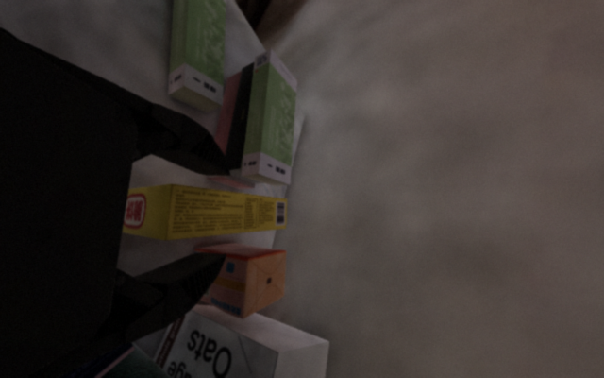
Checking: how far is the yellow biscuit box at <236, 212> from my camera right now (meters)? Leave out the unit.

0.193

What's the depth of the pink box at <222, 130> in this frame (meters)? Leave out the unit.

0.296

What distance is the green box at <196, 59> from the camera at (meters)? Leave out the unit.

0.243

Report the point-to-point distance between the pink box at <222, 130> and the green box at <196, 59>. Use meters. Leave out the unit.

0.093

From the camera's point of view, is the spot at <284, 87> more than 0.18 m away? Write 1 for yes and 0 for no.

1

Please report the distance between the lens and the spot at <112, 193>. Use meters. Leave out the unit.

0.063

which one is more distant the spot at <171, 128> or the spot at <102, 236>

spot at <171, 128>

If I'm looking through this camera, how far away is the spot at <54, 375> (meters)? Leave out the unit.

0.060

